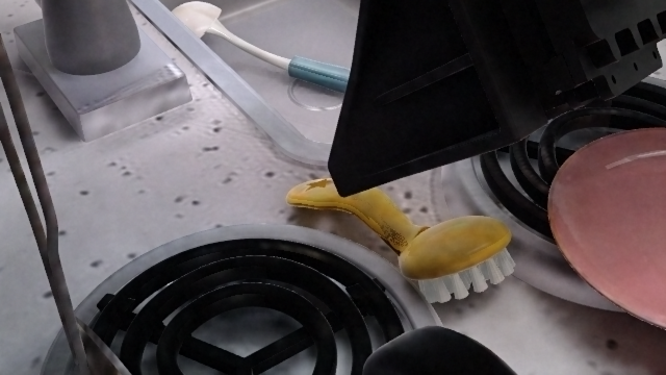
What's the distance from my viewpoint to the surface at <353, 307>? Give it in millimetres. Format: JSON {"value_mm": 274}
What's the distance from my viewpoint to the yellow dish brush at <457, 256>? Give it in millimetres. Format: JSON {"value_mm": 273}
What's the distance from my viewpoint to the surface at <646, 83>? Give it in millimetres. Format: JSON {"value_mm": 360}
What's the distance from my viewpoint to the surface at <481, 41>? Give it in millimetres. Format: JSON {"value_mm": 209}
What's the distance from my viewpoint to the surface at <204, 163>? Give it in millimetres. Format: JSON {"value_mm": 360}
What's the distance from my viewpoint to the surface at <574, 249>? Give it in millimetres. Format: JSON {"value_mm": 279}
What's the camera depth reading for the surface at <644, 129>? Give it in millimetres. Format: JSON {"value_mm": 317}
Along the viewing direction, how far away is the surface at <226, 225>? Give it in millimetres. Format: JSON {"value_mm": 331}
